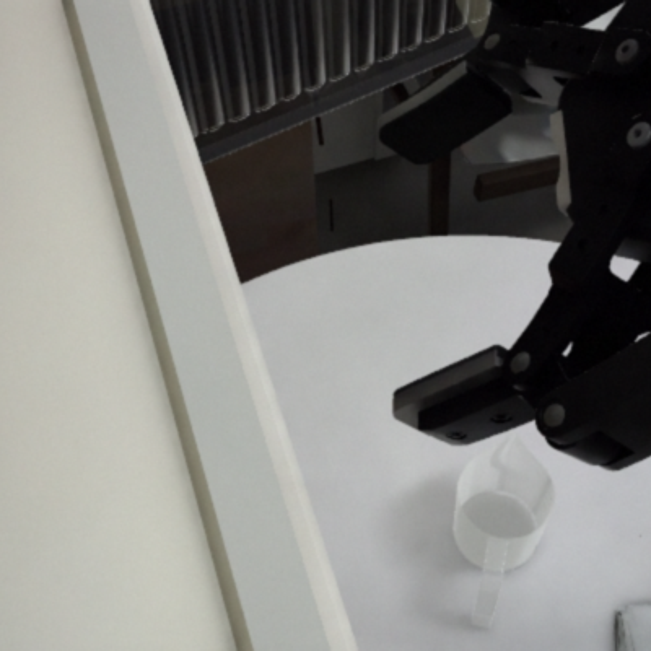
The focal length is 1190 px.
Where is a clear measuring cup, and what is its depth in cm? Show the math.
Pixel: (493, 506)
Edges: (454, 509), (535, 548)
Apparent size = sqrt((535 - 454)^2 + (548 - 509)^2) = 90 px
Actual size ≈ 7.6 cm
Distance = focal length * actual size / apparent size = 1190 * 7.6 / 90 = 100.5 cm
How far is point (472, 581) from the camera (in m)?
1.00
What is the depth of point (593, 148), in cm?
28.6
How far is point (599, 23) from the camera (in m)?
1.60
